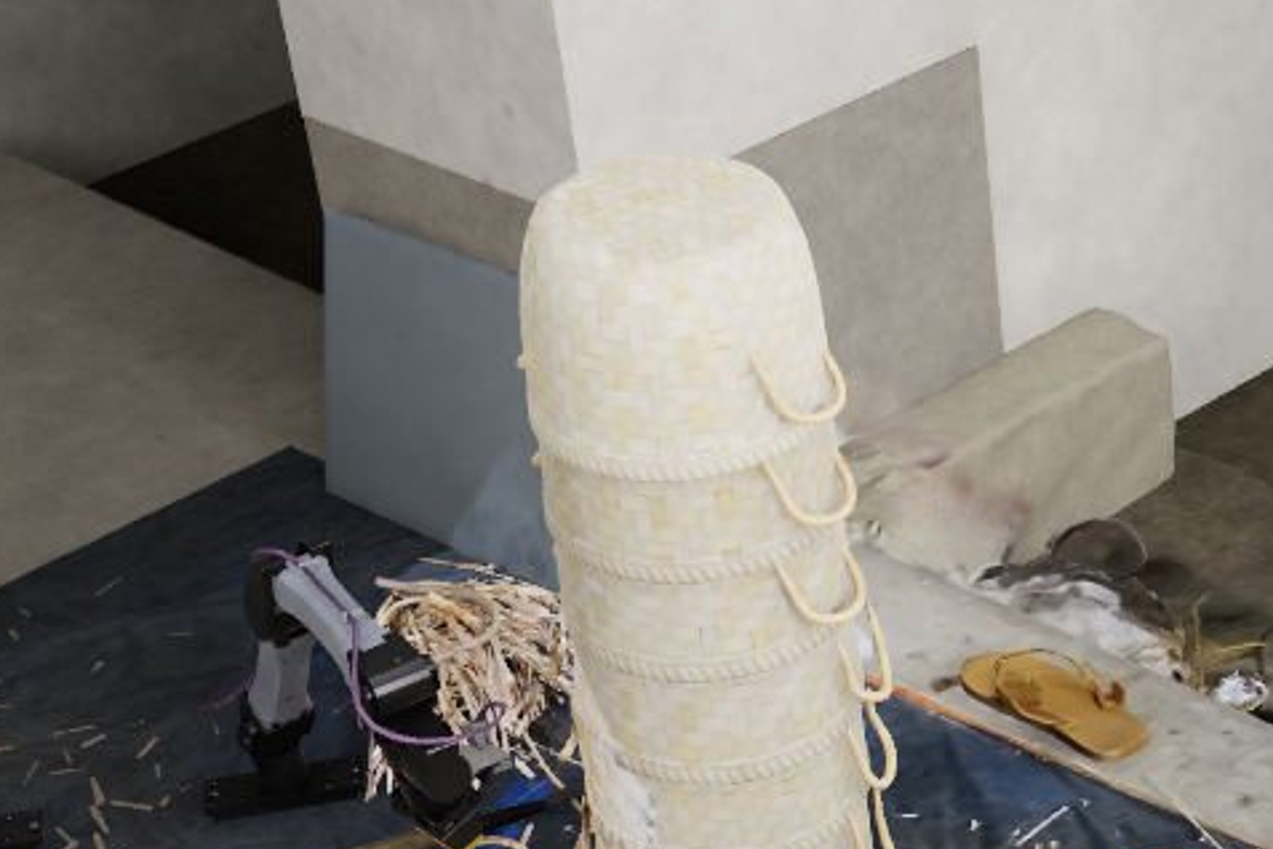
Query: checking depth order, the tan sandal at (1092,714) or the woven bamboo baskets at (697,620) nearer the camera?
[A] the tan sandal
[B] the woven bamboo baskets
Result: B
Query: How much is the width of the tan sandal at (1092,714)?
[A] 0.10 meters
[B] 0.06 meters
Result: A
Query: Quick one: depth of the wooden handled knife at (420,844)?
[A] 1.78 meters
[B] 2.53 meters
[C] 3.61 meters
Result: C
